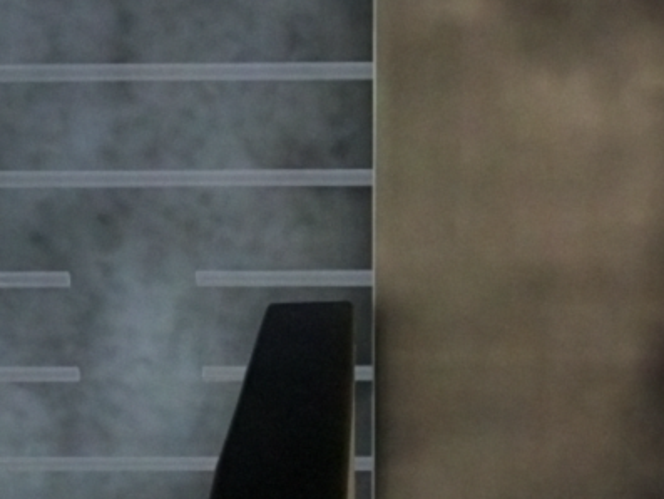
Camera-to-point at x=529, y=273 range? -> 7.8cm
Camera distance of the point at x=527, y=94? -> 7.4cm
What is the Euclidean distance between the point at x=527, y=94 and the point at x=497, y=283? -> 1.5cm
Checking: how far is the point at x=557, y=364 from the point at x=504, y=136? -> 1.9cm
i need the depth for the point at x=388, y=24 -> 7.2cm
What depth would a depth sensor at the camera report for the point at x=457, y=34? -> 7.2cm
